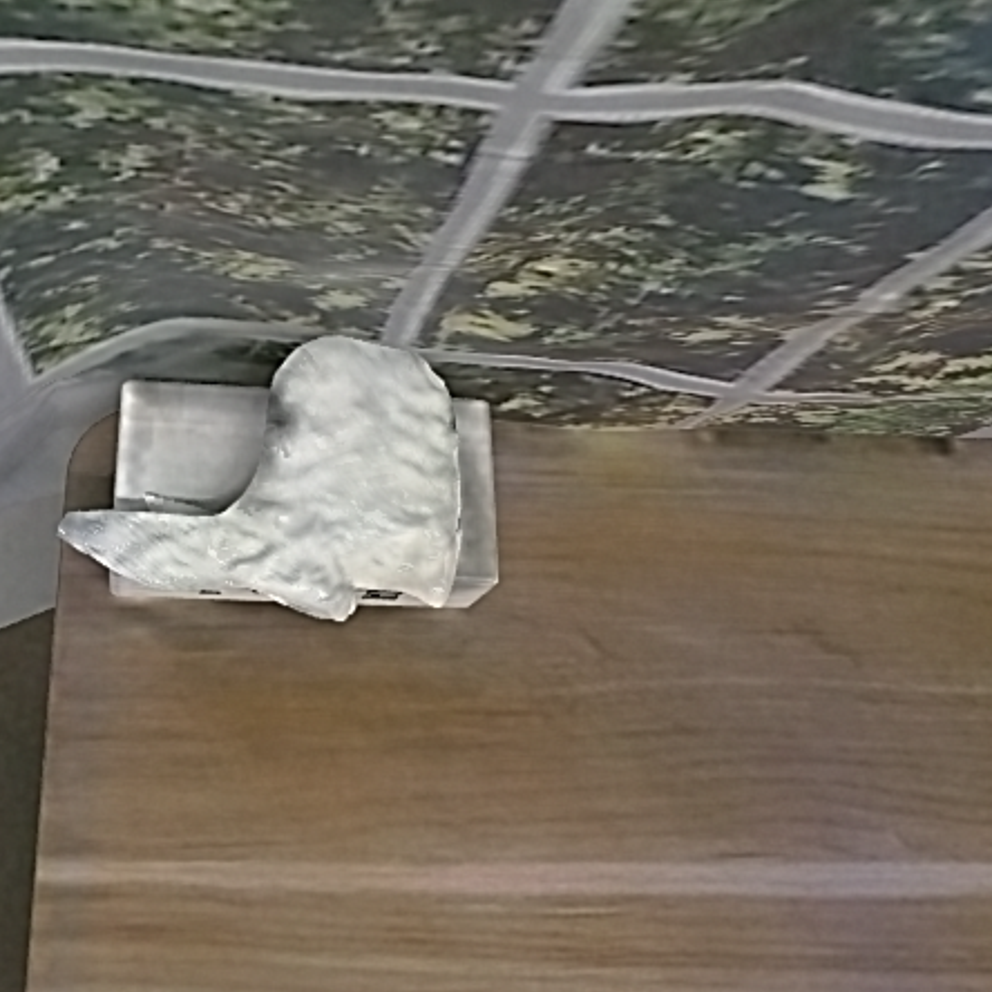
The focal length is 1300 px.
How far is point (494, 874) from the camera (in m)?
0.48
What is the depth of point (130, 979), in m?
0.45
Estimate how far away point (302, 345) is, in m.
0.46
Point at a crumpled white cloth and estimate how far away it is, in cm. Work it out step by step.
Pixel: (385, 481)
Opposite edges: (250, 587), (293, 351)
Size in pixels = sqrt((293 - 250)^2 + (587 - 351)^2) = 240 px
Real size ≈ 8.5 cm
Distance from the camera = focal length * real size / size in pixels = 1300 * 8.5 / 240 = 46.0 cm
